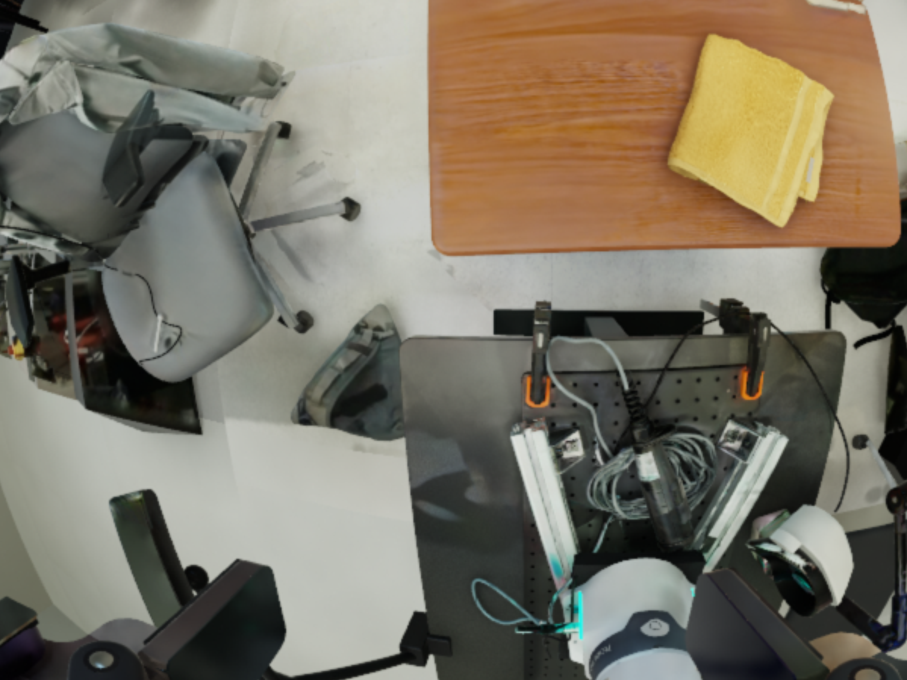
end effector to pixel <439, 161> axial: 378 mm
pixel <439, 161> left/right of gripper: left
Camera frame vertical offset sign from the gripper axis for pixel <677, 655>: down
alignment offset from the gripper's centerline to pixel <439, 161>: 62 mm left; 231 mm up
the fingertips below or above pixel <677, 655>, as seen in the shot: above
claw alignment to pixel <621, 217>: 133 mm right; 165 mm up
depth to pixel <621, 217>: 461 mm
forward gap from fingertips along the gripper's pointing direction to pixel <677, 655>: 252 mm
